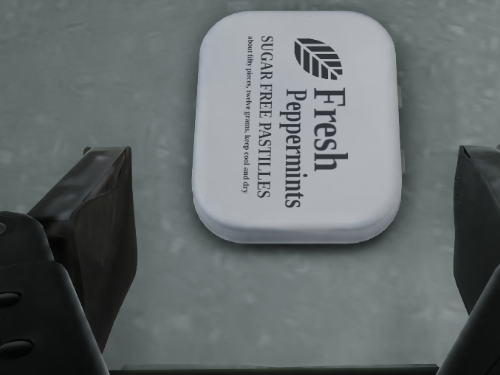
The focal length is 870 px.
the small white case seen at (x=334, y=95) grip opening = 48mm.
